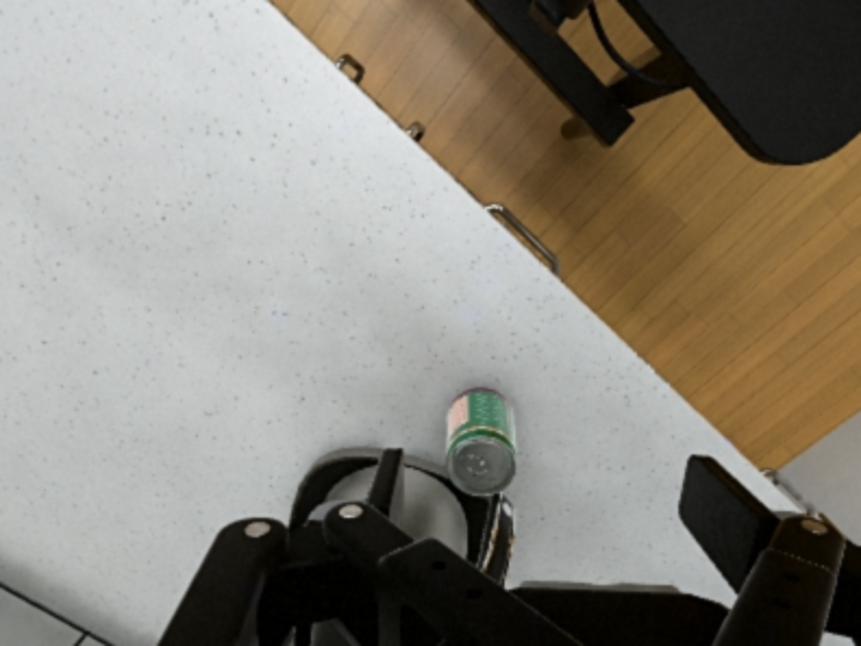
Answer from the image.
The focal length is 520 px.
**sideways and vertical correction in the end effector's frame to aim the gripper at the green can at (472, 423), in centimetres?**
Left: 1.3 centimeters; down: 6.9 centimeters

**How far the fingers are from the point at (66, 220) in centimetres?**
44.1 centimeters

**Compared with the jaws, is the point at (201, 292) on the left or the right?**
Left

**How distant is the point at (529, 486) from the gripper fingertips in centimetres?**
33.3 centimeters

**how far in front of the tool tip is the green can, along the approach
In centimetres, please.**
20.8 centimeters

